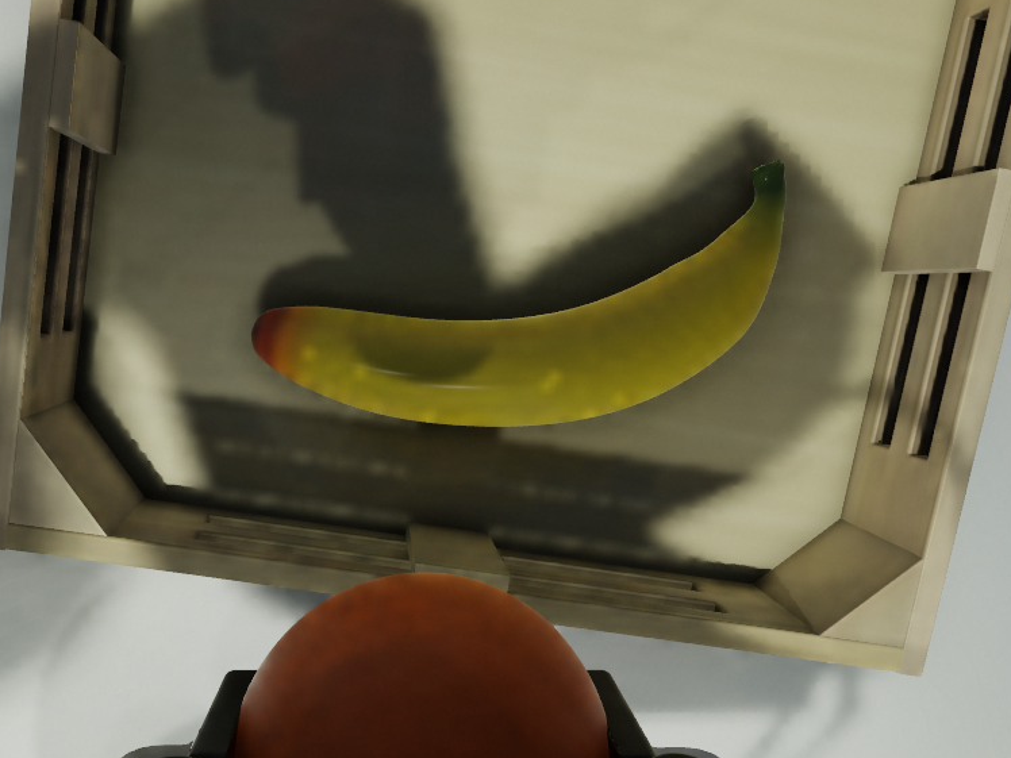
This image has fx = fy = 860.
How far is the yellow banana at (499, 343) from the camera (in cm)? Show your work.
Actual size ≈ 15.2 cm
Edges: (323, 395), (776, 262)
Apparent size = √((776 − 323)² + (395 − 262)²) = 472 px
Distance = focal length × actual size ÷ apparent size = 860 × 15.2 ÷ 472 = 27.7 cm
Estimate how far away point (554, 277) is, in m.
0.30
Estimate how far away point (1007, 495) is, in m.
0.32
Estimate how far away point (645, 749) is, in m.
0.14
